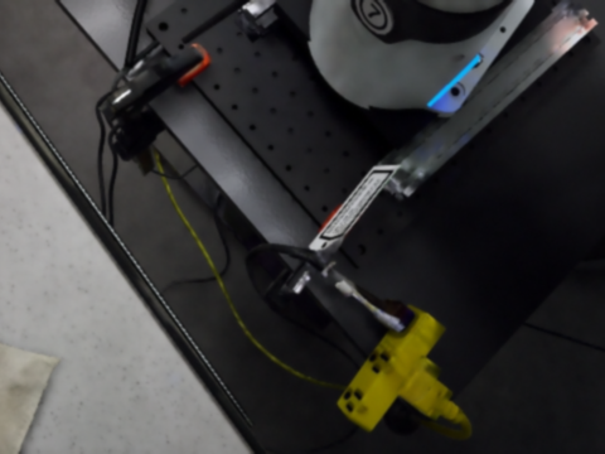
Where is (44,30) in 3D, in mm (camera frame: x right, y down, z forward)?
(-625, -475, 1304)

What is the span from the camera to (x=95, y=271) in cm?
42.8

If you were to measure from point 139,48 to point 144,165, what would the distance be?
18.2 cm

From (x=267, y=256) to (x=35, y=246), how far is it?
84.6cm

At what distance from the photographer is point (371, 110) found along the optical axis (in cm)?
48.9

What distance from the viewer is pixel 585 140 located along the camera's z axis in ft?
1.897

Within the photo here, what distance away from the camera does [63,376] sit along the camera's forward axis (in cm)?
41.3

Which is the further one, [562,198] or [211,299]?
[211,299]

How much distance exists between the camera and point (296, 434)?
127.8 centimetres

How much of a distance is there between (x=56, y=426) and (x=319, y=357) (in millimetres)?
946

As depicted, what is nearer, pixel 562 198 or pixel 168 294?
pixel 562 198

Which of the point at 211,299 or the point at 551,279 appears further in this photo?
the point at 211,299

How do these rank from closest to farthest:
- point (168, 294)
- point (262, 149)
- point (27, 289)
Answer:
1. point (27, 289)
2. point (262, 149)
3. point (168, 294)

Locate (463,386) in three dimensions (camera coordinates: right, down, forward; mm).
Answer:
(149, 148, 519)

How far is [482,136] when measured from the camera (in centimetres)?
54.4

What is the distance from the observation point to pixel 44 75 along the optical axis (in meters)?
1.289

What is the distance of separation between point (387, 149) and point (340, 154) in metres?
0.046

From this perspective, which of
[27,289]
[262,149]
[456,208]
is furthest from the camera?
[456,208]

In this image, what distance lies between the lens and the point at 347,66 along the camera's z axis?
458 millimetres

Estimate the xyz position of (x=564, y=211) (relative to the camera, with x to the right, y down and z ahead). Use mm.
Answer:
(260, -16, 563)

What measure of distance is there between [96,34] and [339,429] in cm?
106.6

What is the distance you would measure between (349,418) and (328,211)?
180mm

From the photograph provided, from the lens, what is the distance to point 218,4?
51.5 centimetres
